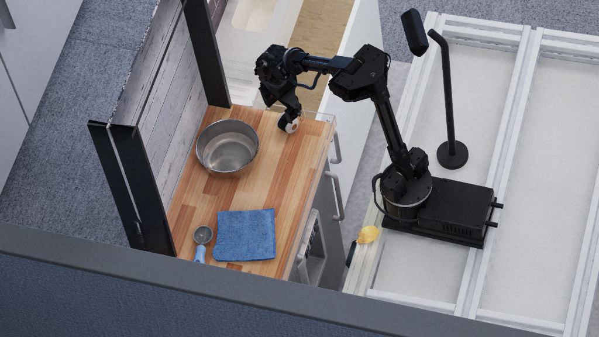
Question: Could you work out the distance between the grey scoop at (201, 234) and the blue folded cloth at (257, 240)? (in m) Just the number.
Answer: 0.11

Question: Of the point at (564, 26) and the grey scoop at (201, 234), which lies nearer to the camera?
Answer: grey scoop at (201, 234)

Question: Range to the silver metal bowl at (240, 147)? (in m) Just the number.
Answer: 3.58

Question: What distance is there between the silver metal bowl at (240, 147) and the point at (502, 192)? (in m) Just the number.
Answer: 0.50

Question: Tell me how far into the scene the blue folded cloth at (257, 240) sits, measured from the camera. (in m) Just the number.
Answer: 3.46

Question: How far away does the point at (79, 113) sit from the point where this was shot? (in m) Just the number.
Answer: 4.35

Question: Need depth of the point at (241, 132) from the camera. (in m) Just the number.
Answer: 3.57

